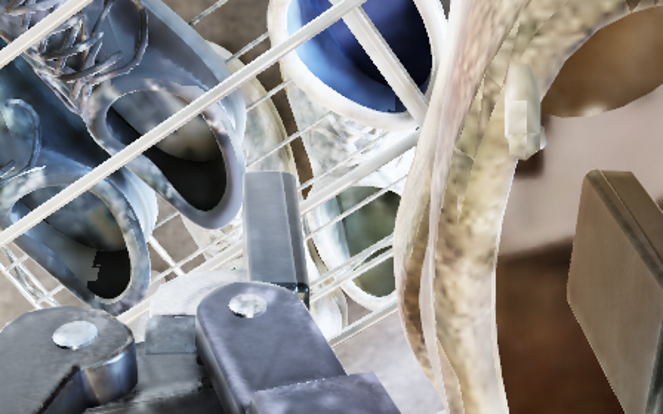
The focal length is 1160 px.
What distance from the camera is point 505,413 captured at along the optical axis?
16.2cm

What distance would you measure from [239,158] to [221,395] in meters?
0.497

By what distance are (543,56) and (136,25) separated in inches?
19.48

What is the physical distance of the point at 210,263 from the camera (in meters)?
0.242

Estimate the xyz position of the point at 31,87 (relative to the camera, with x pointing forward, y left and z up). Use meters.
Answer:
(0.647, 0.169, 0.068)

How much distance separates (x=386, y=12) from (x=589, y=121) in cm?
44.0

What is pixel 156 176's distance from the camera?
624mm

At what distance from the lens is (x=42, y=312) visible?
0.122 m

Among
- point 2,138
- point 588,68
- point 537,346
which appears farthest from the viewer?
point 2,138

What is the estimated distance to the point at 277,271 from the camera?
0.447ft

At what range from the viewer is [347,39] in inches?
24.80

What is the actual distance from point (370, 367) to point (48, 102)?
1.285ft

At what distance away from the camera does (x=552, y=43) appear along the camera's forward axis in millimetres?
133

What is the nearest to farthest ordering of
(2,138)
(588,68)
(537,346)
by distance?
(588,68), (537,346), (2,138)

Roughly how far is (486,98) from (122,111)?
525 mm

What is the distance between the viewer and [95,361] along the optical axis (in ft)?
0.374

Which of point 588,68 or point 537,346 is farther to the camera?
point 537,346

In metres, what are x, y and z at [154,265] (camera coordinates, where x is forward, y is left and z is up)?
(0.896, 0.138, -0.046)

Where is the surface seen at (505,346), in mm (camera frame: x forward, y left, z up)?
(210, -31, -25)

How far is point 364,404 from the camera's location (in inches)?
4.01

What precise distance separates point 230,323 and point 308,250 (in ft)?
2.431
